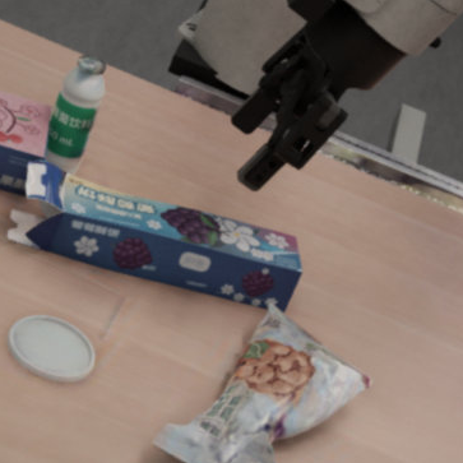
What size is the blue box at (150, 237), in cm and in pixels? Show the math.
Actual size: about 23.1 cm
Edges: (39, 204), (298, 282)
Apparent size = sqrt((298 - 39)^2 + (282 - 204)^2) = 270 px
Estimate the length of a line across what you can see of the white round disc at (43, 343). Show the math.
Actual size: about 7.1 cm
Edges: (11, 327), (93, 368)
Apparent size = sqrt((93 - 11)^2 + (368 - 327)^2) = 92 px
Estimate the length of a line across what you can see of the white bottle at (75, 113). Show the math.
Actual size: about 3.7 cm
Edges: (54, 106), (95, 120)
Apparent size = sqrt((95 - 54)^2 + (120 - 106)^2) = 43 px
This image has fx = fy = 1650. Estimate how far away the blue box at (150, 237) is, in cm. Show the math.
Distance from the camera = focal length * actual size / apparent size = 1650 * 23.1 / 270 = 141.2 cm
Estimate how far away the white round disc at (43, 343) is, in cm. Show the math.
Distance from the camera = focal length * actual size / apparent size = 1650 * 7.1 / 92 = 127.3 cm
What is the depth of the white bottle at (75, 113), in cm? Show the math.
Distance from the camera = focal length * actual size / apparent size = 1650 * 3.7 / 43 = 142.0 cm
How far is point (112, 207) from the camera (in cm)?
138.0
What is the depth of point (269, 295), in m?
1.406
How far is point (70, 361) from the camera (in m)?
1.267
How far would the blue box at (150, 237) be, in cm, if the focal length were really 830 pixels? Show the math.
Distance from the camera = focal length * actual size / apparent size = 830 * 23.1 / 270 = 71.0 cm
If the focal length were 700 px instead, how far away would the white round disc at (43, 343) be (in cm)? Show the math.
Distance from the camera = focal length * actual size / apparent size = 700 * 7.1 / 92 = 54.0 cm
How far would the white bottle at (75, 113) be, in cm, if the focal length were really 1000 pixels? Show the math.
Distance from the camera = focal length * actual size / apparent size = 1000 * 3.7 / 43 = 86.0 cm
